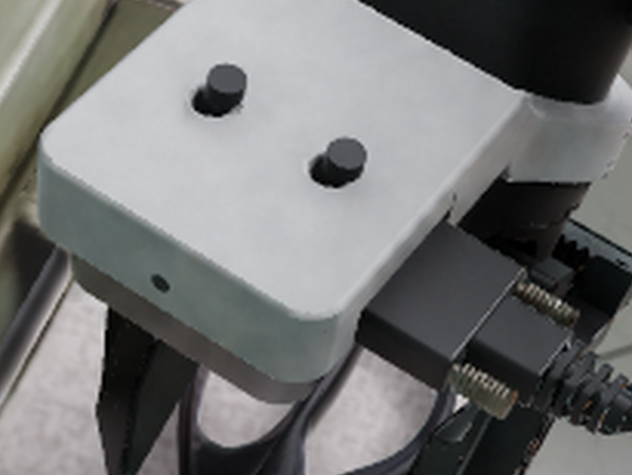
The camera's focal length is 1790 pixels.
Out of pixel x=365, y=177 and pixel x=72, y=1, which one is the farther away? Tell me briefly.
Comparing pixel x=365, y=177 with pixel x=72, y=1, the object at greater depth is pixel x=72, y=1.
Out of pixel x=10, y=124 and pixel x=396, y=44, which one is the farther away? Tell me briefly.
Comparing pixel x=10, y=124 with pixel x=396, y=44, the object at greater depth is pixel x=10, y=124.
Out of pixel x=476, y=226 and pixel x=1, y=331, which one is the farther away? Tell me briefly.
Comparing pixel x=476, y=226 with pixel x=1, y=331, the object at greater depth is pixel x=1, y=331.
Find the depth of pixel x=121, y=303. Tell me briefly.
Looking through the camera, pixel x=121, y=303 is about 257 millimeters away.
